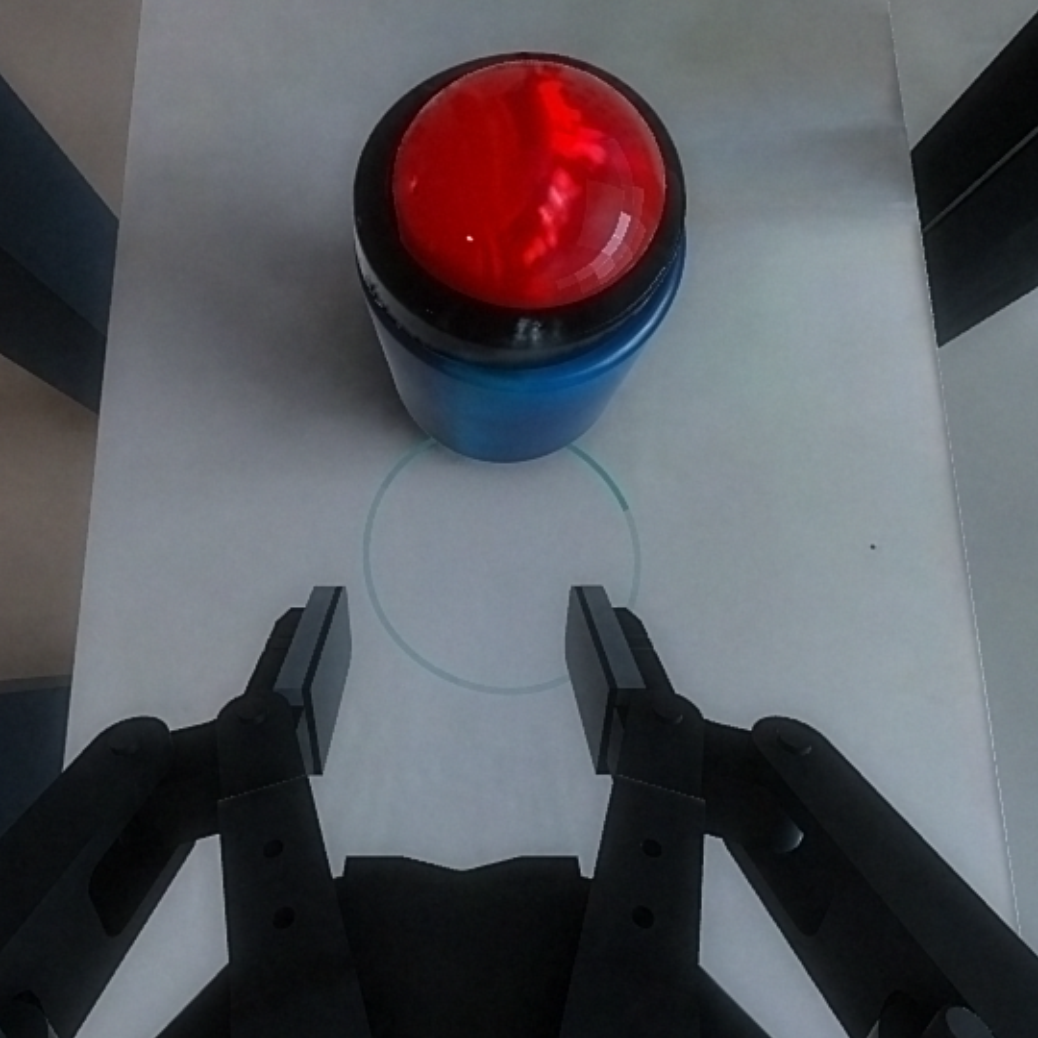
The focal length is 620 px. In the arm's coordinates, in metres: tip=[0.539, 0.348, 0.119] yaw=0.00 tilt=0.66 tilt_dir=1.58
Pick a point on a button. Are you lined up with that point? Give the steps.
Button: at (466, 245)
Where the gripper would land if lowered vertically: (459, 633)
Gap right in the picture ≈ 0.002 m
Gap up in the picture ≈ 0.103 m
Picture right, in the arm's axes = (cos(yaw), sin(yaw)) = (cos(0.00), sin(0.00)) = (1.000, 0.000)
Picture up, in the arm's axes = (-sin(yaw), cos(yaw)) = (0.000, 1.000)
Move = gap right · picture right + gap up · picture up = 0.002 · (1.000, 0.000) + 0.103 · (0.000, 1.000) = (0.002, 0.103) m
Goal = tip + move = (0.539, 0.348) + (0.002, 0.103) = (0.541, 0.451) m
Distance to move = √(0.002² + 0.103²) = 0.103 m
Lined up (within 0.02 m)? 0.103 ≥ 0.02, so no
